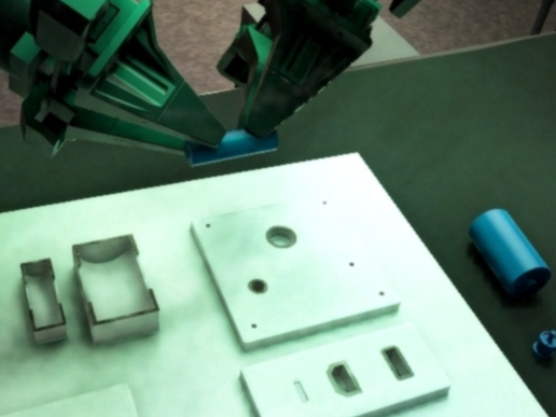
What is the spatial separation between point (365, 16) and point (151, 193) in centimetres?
22.4

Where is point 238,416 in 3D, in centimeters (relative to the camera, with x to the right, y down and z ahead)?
(-2.2, 11.7, 41.6)

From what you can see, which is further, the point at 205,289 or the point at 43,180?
the point at 43,180

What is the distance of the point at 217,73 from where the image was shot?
2.065 metres

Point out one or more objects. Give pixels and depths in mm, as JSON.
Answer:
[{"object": "blue thin cylinder", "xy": [195, 157], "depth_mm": 377}, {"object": "small blue cylindrical connector", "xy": [548, 341], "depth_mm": 472}, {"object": "blue thick cylinder", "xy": [513, 270], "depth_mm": 499}]

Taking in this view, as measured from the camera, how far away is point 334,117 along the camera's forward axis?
648 mm

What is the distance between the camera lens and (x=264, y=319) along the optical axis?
45.6cm

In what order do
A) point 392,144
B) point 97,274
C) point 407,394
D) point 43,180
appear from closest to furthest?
point 407,394 → point 97,274 → point 43,180 → point 392,144

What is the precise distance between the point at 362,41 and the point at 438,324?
200mm

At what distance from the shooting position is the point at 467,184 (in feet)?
1.977

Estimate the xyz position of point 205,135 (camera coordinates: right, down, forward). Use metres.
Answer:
(-0.037, -0.037, 0.373)

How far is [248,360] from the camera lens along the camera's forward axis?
0.444 meters

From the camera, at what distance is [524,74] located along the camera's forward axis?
29.29 inches

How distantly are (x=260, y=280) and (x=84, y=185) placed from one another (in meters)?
0.162

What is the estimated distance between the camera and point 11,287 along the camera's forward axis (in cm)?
46.2

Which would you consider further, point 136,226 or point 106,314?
point 136,226

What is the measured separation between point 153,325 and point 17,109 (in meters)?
1.542

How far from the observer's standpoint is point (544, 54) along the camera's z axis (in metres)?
0.781
